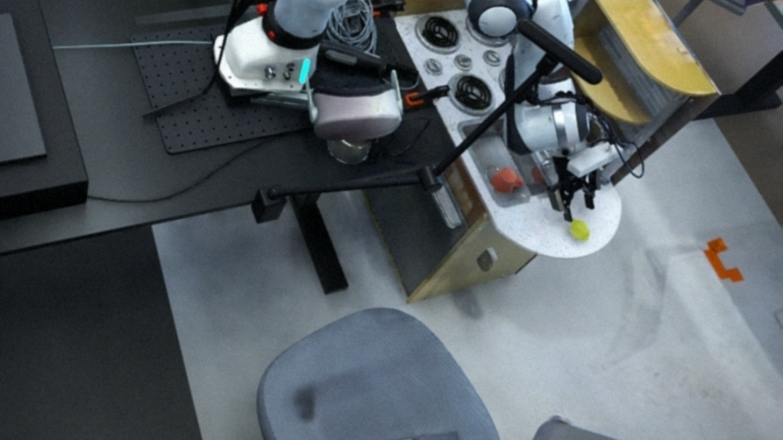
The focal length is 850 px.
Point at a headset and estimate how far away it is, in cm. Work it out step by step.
Pixel: (346, 106)
Edge pixels: (308, 108), (401, 104)
Span in pixels = sqrt((401 - 308)**2 + (108 - 104)**2) = 93 px
Physical span ~ 19.2 cm
Depth = focal length * physical span / span in pixels = 850 * 19.2 / 93 = 175.5 cm
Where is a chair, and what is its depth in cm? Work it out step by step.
Pixel: (318, 402)
Edge pixels: (258, 386), (473, 386)
Span in pixels = 473 - 258 = 215 px
Physical span ~ 47.8 cm
Depth = focal length * physical span / span in pixels = 850 * 47.8 / 215 = 189.0 cm
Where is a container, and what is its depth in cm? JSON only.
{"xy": [360, 149], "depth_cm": 177.3}
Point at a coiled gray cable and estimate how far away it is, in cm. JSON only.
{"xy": [356, 2], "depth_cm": 198.9}
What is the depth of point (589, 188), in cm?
200.3
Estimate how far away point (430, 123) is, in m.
1.935
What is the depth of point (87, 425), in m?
2.037
